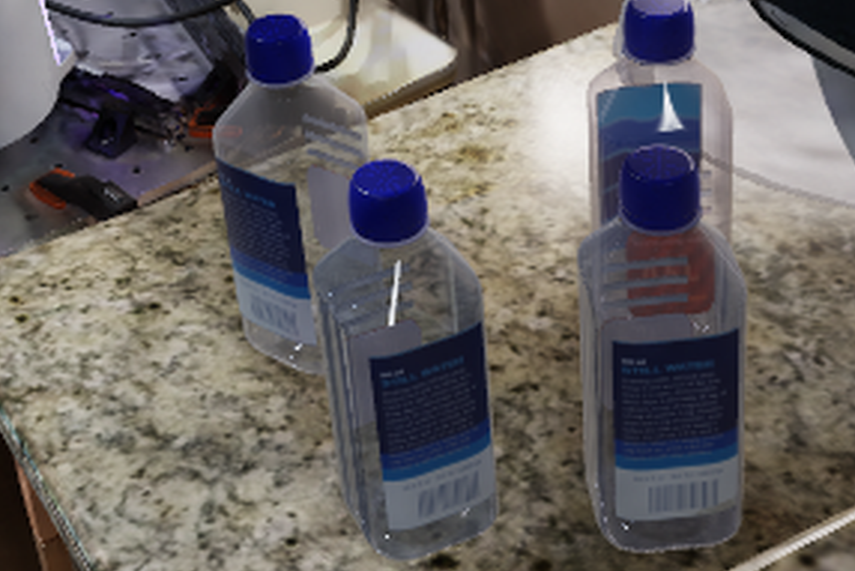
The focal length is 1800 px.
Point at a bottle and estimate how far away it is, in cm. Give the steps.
Position in the image: (647, 282)
Edges: (583, 383), (743, 377)
Apparent span = √((743 − 583)² + (383 − 377)²) = 160 px
Real span ≈ 6.4 cm
Distance from the camera = focal length × real span / apparent span = 1800 × 6.4 / 160 = 72.0 cm
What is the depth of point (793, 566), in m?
0.601
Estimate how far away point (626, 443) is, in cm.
72.7
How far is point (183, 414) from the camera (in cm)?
87.4
